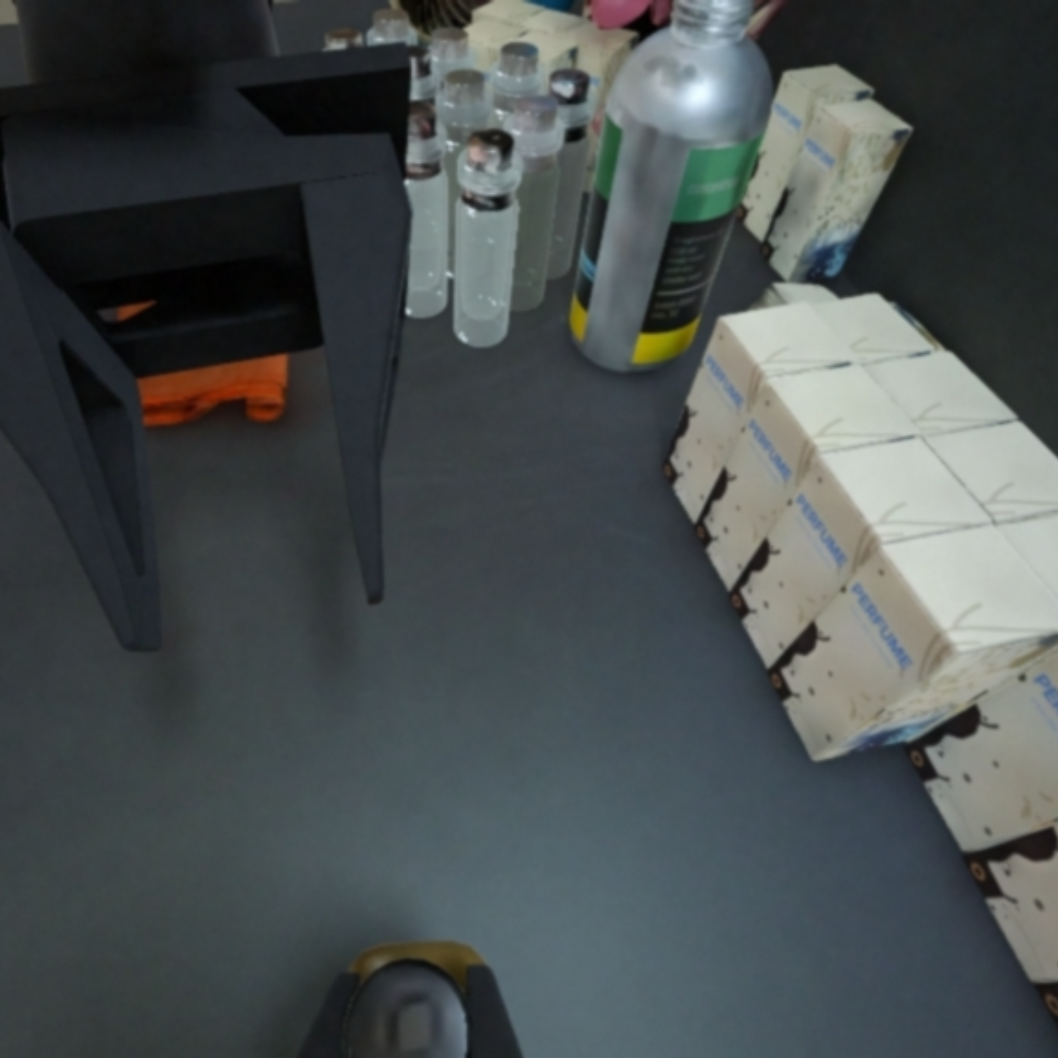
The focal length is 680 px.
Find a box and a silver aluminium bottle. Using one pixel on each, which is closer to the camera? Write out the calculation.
Box: at (875, 157), depth: about 37.2 cm
Silver aluminium bottle: at (645, 186), depth: about 29.9 cm
Depths: 29.9 < 37.2
Answer: silver aluminium bottle
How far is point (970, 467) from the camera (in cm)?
22.1
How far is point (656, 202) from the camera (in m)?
0.302
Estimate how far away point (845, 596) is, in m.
0.220
